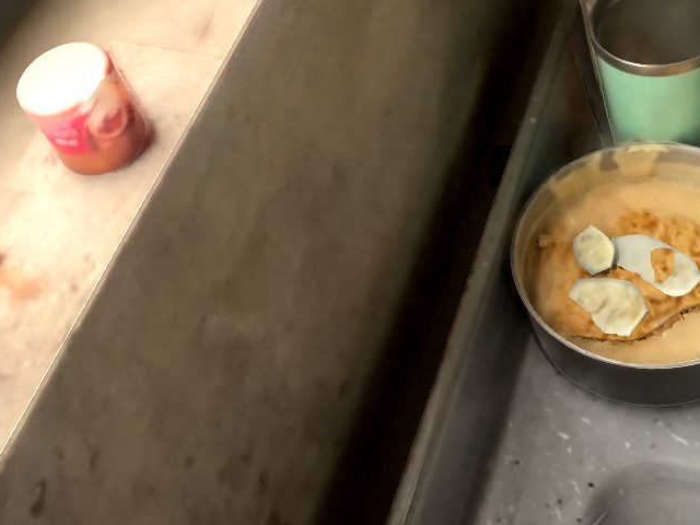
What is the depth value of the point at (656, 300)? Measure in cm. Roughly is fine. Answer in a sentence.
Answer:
The point at (656, 300) appears at a camera distance of 66 centimeters.
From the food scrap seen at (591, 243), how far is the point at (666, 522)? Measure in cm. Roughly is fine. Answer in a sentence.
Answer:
The point at (666, 522) lies at a distance from the food scrap seen at (591, 243) of about 18 centimeters.
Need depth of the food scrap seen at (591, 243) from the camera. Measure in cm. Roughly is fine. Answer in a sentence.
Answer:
The camera is separated from the food scrap seen at (591, 243) by 69 centimeters.
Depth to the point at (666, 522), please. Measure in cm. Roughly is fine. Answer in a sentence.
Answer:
The camera sees the point at (666, 522) at a depth of 66 centimeters.
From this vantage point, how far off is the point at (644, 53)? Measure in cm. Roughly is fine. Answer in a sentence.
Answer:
Along the camera's viewing axis, the point at (644, 53) is 74 centimeters out.
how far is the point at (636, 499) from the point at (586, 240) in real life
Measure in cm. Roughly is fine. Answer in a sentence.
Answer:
The vector from the point at (586, 240) to the point at (636, 499) has a length of 17 centimeters.
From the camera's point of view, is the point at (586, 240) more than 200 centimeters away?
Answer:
no
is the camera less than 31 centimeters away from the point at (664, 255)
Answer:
no
